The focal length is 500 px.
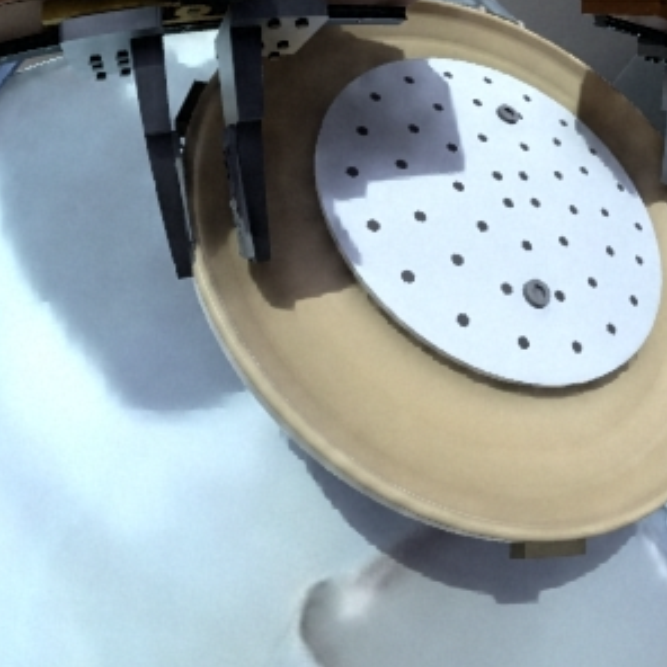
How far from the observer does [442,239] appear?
0.17 metres

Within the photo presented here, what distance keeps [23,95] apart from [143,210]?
0.467 feet

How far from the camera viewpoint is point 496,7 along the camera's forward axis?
0.44m

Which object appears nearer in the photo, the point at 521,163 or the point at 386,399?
the point at 386,399

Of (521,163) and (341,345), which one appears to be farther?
(521,163)

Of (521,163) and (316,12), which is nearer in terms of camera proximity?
(316,12)

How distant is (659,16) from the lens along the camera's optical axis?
0.435 feet

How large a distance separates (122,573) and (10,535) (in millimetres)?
57

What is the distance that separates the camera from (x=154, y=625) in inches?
7.46

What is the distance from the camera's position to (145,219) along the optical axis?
260 millimetres

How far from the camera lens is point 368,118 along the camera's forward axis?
0.613 feet

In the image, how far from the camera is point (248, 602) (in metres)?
0.20

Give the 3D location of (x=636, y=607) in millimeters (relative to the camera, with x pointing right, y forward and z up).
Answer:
(174, 231, -172)

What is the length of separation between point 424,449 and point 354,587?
4.26 inches

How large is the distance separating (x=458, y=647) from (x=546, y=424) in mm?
135

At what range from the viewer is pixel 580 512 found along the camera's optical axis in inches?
5.48

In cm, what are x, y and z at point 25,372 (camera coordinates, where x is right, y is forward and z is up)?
(-15.3, 21.7, -2.3)

